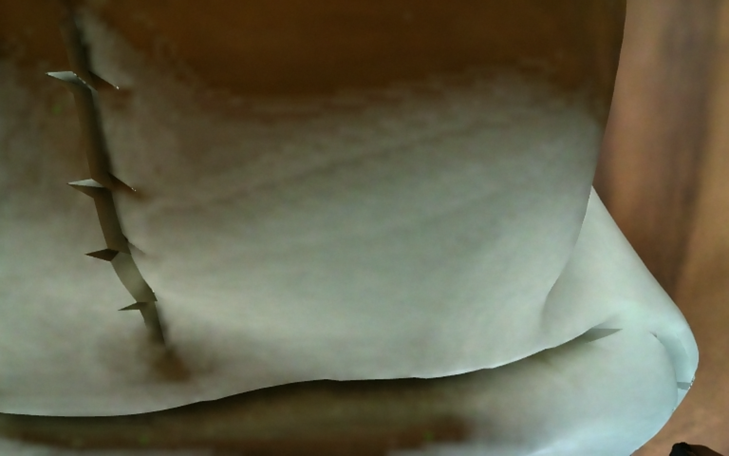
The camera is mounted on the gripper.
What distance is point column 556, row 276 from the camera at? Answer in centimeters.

5.1 cm

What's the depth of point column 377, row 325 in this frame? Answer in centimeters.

4.9 cm

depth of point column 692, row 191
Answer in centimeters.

7.9 cm

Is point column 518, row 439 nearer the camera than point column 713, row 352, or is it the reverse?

point column 518, row 439

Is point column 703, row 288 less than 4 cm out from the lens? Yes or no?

no

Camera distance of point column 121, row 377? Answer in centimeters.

5.1 cm

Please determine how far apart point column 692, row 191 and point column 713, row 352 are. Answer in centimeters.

4.3 cm

